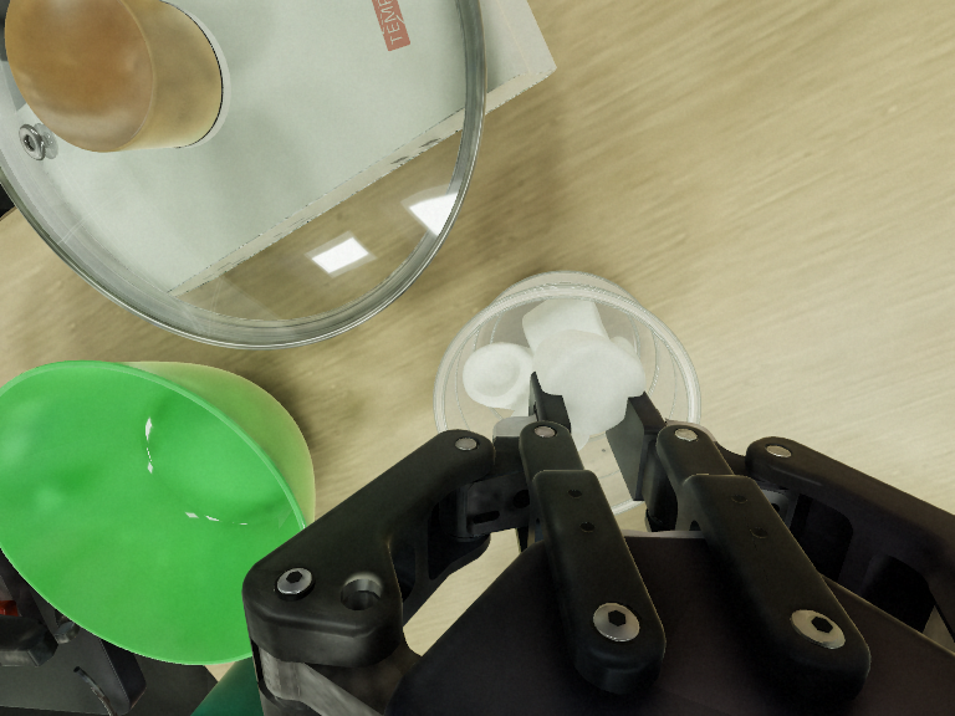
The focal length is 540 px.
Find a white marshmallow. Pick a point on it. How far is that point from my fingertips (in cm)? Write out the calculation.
Where the fingertips would meet: at (580, 400), depth ≈ 16.9 cm
White marshmallow: at (481, 379), depth ≈ 22.1 cm
Ahead = object depth - fingertip depth = 22.1 - 16.9 = 5.2 cm
Right of the fingertips ≈ -3.0 cm
Down from the fingertips ≈ -0.4 cm
Total distance = √(ahead² + right² + down²) = √(5.2² + (-3.0)² + (-0.4)²) = 6.0 cm
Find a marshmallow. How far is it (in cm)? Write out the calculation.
Location: (608, 368)
Opposite edges: (561, 395), (625, 350)
Span in the image = √((625 - 561)² + (395 - 350)²) = 78 px
Real span ≈ 2.1 cm
Depth = focal length · real span / span in the image = 540 · 2.1 / 78 = 14.5 cm
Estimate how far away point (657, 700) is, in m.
0.07
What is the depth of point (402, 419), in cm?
27.3
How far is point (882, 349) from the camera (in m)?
0.22
